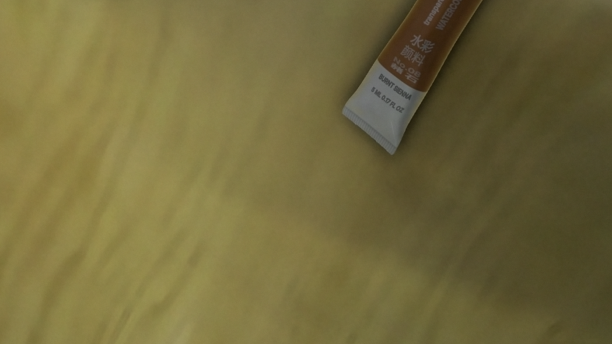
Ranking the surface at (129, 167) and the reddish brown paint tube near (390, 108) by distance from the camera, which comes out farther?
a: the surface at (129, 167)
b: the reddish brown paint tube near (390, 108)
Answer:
a
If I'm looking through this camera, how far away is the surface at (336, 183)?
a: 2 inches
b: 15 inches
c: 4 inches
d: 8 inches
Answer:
d
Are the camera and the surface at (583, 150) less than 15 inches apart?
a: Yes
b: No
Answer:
a
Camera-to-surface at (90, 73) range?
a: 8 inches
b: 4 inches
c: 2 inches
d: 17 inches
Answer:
a
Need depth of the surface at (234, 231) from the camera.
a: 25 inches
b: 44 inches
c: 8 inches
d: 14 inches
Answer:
c
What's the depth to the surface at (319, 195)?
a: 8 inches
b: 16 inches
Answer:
a
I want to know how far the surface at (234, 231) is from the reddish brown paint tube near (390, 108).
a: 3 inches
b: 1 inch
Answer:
a
